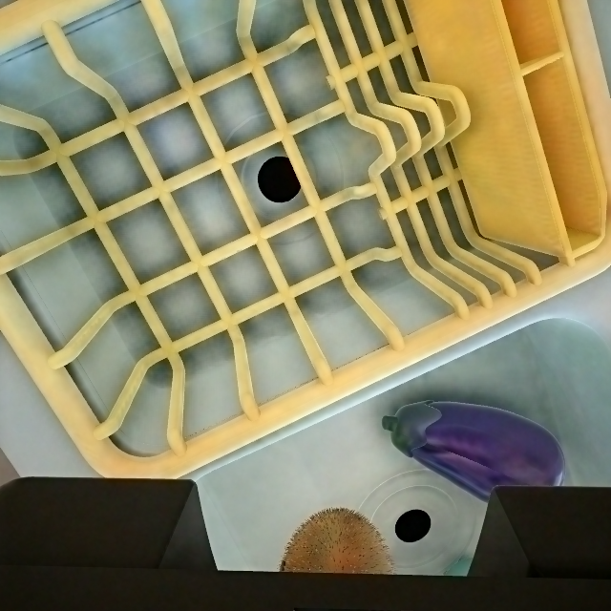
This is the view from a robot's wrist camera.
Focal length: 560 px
**Question:** Please report the distance between the lens and the yellow dish rack seen at (533, 158). Answer in a sentence.
**Answer:** The depth at the yellow dish rack seen at (533, 158) is 16.3 cm.

**Question:** What's the distance to the spot at (155, 276) from the camera position? Answer in a sentence.
**Answer:** The spot at (155, 276) has a depth from the camera of 21.4 cm.

**Question:** Which has the lower depth value, the spot at (488, 160) or the purple eggplant seen at (437, 431)? Answer in a sentence.
**Answer:** Comparing how far the spot at (488, 160) and the purple eggplant seen at (437, 431) are from the camera, the nearer is the spot at (488, 160).

